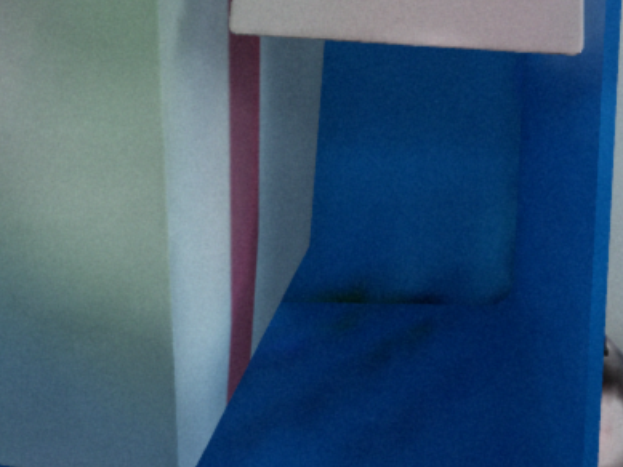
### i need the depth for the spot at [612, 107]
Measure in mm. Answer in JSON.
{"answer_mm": 138}

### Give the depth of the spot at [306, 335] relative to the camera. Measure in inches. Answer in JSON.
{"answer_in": 11.2}

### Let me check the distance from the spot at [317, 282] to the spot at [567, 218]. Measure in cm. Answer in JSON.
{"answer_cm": 15.1}

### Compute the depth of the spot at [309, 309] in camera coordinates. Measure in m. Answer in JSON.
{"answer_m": 0.310}

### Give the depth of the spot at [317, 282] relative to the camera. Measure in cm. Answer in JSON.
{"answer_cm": 31.5}

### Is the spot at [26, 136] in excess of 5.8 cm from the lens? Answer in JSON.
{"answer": true}

